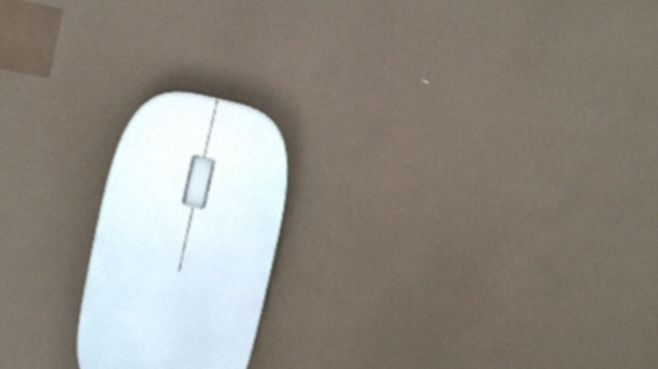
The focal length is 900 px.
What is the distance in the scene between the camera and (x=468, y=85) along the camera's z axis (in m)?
0.30

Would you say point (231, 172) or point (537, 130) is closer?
point (231, 172)

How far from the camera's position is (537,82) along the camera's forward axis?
1.002ft

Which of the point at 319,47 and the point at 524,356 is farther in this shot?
the point at 524,356

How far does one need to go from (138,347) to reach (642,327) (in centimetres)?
17.6

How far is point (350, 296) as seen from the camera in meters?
0.32

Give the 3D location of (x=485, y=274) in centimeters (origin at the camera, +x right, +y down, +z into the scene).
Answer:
(5.4, 3.1, 31.8)

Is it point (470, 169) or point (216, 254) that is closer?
point (216, 254)

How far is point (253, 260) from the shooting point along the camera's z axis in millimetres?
287

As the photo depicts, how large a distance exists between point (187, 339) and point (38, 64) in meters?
0.10

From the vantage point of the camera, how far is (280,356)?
32.0cm

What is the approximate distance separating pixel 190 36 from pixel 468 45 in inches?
3.61

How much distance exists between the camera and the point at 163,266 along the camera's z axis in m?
0.28

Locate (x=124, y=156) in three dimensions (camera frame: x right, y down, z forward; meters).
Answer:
(-0.064, -0.009, 0.282)

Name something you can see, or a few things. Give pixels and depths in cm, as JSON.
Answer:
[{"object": "white mouse", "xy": [151, 314], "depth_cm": 28.8}]

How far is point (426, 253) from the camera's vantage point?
1.034ft

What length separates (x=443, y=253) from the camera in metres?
0.32
